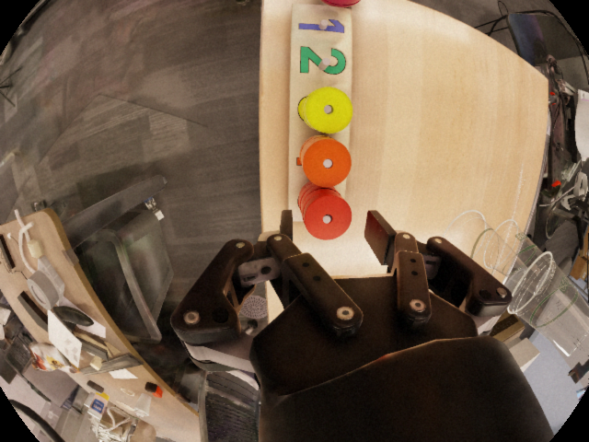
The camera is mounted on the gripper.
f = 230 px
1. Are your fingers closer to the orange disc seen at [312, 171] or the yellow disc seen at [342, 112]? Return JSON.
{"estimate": "orange disc"}
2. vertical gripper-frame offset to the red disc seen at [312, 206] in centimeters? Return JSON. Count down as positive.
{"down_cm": -0.7}
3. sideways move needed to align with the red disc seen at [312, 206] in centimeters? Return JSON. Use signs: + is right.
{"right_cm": -1.1}
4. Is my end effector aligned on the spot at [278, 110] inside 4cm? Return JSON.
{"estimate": false}
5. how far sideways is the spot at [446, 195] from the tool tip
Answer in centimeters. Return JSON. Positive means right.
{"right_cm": 16.3}
